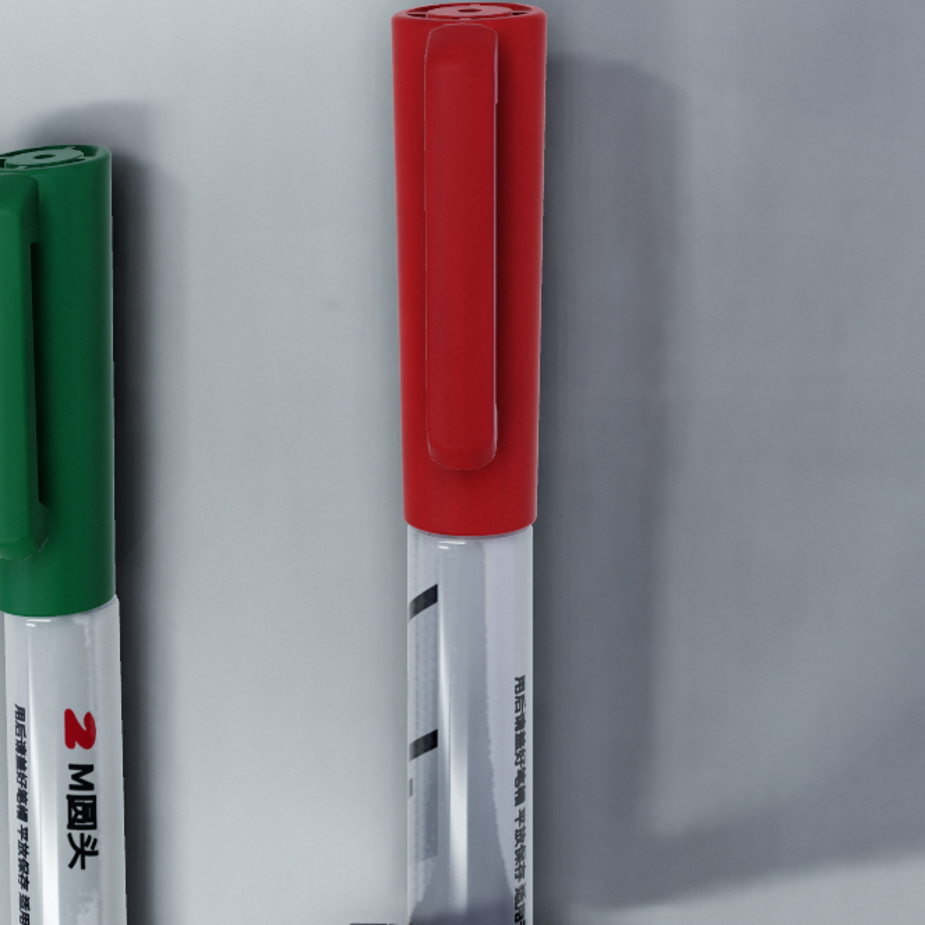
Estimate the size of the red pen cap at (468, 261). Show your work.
Actual size ≈ 4.0 cm
Edge pixels: (468, 3), (468, 535)
Apparent size = 535 - 3 = 532 px
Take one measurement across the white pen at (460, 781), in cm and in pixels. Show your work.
Actual size ≈ 1.0 cm
Edge pixels: (407, 781), (532, 781)
Apparent size = 532 - 407 = 125 px
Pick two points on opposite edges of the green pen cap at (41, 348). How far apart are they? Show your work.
Actual size ≈ 4.1 cm
Edge pixels: (39, 146), (44, 616)
Apparent size = √((44 - 39)² + (616 - 146)²) = 470 px
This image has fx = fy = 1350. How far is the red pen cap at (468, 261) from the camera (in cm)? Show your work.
Depth = focal length × actual size / apparent size = 1350 × 4.0 / 532 = 10.2 cm
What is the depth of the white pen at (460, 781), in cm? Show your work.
Depth = focal length × actual size / apparent size = 1350 × 1.0 / 125 = 10.8 cm
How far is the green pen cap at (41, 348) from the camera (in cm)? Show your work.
Depth = focal length × actual size / apparent size = 1350 × 4.1 / 470 = 11.8 cm
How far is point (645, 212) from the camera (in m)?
0.12
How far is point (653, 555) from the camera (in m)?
0.13
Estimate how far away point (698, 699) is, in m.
0.13
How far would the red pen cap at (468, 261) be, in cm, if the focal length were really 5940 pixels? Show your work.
Depth = focal length × actual size / apparent size = 5940 × 4.0 / 532 = 44.7 cm
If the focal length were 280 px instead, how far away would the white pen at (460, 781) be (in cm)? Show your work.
Depth = focal length × actual size / apparent size = 280 × 1.0 / 125 = 2.2 cm
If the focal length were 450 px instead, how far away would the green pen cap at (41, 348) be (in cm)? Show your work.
Depth = focal length × actual size / apparent size = 450 × 4.1 / 470 = 3.9 cm
